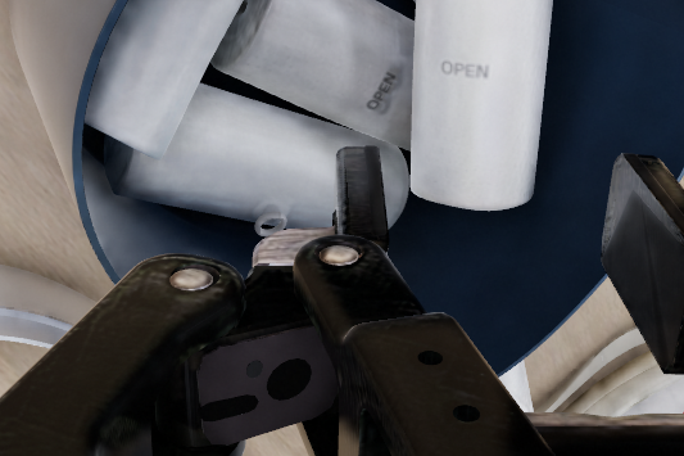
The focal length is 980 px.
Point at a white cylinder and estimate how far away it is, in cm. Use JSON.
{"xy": [474, 140], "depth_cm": 23.9}
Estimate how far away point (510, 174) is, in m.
0.245
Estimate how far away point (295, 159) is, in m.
0.257
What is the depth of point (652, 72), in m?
0.241
